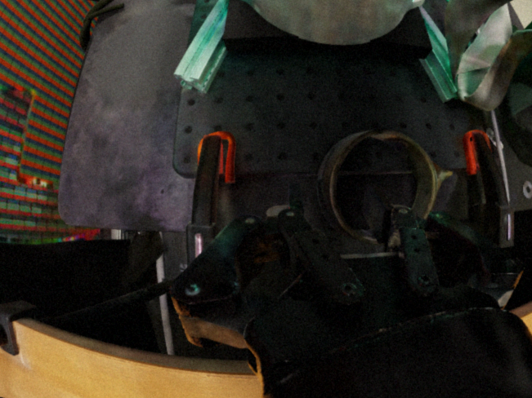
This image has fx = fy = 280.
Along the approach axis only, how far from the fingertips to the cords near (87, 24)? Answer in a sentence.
Along the tool axis, the cords near (87, 24) sit beyond the tool tip by 5.6 inches.
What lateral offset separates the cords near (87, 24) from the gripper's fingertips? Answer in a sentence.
Taken left-right from the claw, the cords near (87, 24) are located 10.8 inches to the left.
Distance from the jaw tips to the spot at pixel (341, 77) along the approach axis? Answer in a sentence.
The forward distance from the fingertips along the gripper's axis to the spot at pixel (341, 77) is 3.0 inches.
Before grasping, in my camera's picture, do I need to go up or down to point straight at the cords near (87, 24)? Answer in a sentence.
For the jaws to point directly at the cords near (87, 24), the camera frame direction is up.
